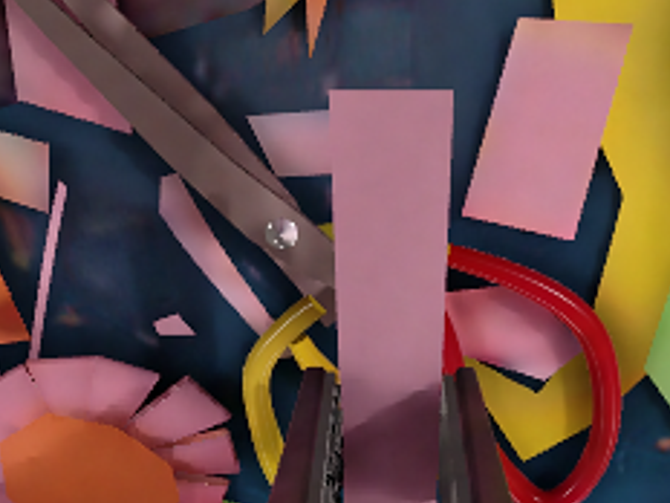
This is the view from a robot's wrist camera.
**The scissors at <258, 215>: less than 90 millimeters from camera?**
No

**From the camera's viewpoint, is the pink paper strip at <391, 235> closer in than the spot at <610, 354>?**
Yes

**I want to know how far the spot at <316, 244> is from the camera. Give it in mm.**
It's about 170 millimeters away.

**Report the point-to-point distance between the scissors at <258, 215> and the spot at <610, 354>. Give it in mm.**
Approximately 98 millimeters.

